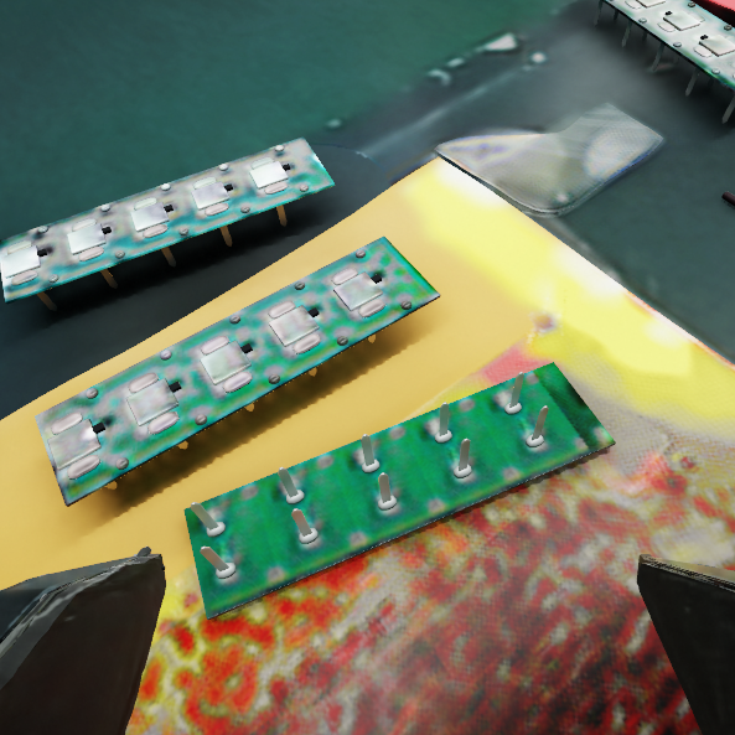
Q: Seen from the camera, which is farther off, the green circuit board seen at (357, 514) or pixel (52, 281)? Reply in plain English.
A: From the camera's viewpoint, the farther of the green circuit board seen at (357, 514) and pixel (52, 281) is pixel (52, 281).
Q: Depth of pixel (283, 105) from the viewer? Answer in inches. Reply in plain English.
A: The camera sees pixel (283, 105) at a depth of 13.7 inches.
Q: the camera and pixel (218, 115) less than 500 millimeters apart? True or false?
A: true
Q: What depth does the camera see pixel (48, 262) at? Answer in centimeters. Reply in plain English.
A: Pixel (48, 262) appears at a camera distance of 25.2 centimeters.
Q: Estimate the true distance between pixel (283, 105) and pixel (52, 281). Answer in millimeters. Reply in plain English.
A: Measured in 3D, the distance from pixel (283, 105) to pixel (52, 281) is 183 millimeters.
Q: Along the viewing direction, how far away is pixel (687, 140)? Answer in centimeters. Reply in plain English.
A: The estimated depth of pixel (687, 140) from the camera is 30.6 centimeters.
